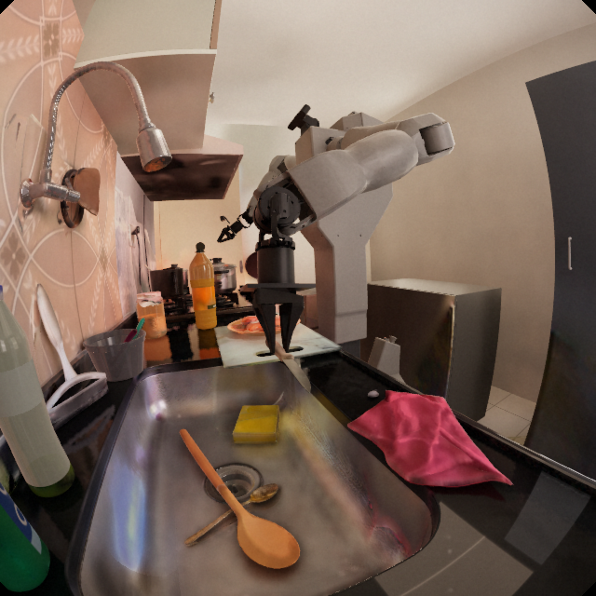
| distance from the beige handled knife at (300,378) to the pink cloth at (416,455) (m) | 0.16 |
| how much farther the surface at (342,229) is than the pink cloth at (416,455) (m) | 0.84 |
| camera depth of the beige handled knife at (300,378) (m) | 0.32 |
